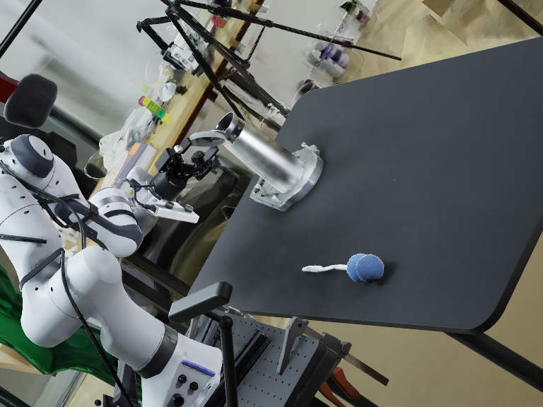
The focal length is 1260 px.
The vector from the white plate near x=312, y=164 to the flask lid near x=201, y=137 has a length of 0.3 meters.
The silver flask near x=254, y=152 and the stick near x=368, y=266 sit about 0.6 meters from each other.
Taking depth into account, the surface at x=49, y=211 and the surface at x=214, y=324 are 0.4 meters apart.
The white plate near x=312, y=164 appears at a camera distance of 3.1 meters.
